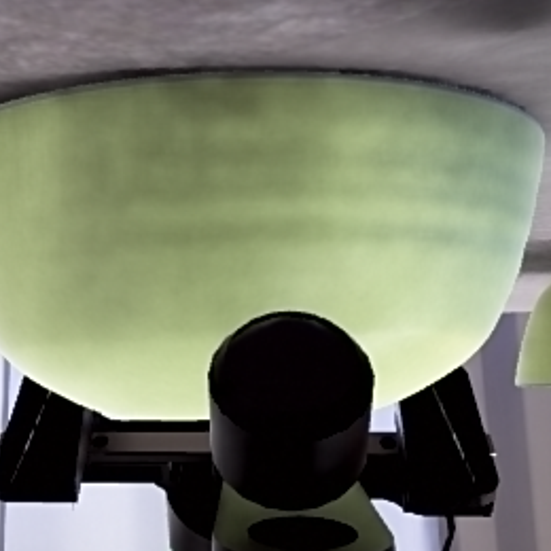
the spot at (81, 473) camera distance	311 millimetres
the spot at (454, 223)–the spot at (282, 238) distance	33 millimetres
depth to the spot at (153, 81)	145 millimetres
